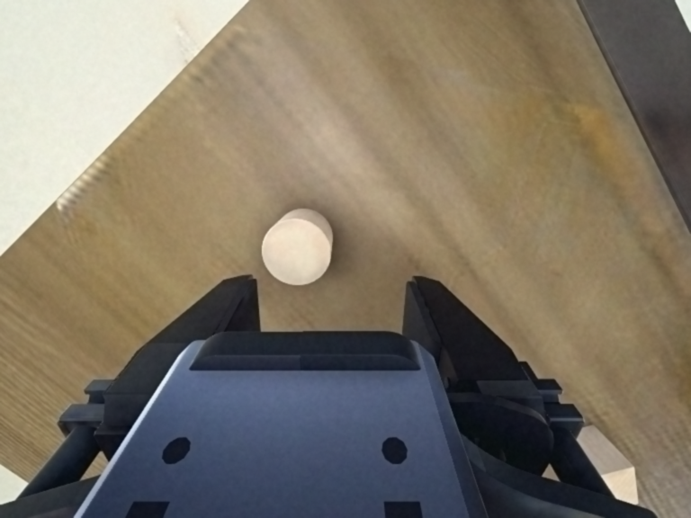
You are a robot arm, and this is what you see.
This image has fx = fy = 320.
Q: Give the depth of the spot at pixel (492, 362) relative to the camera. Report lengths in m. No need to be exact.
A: around 0.06 m
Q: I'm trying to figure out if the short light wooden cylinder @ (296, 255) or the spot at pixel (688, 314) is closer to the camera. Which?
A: the short light wooden cylinder @ (296, 255)
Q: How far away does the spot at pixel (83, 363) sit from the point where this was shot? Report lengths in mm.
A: around 183 mm
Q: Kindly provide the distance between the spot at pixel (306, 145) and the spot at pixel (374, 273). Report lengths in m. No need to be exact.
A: around 0.07 m
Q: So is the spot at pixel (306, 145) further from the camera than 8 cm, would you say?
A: yes
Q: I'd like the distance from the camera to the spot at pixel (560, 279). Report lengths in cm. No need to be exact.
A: around 17 cm
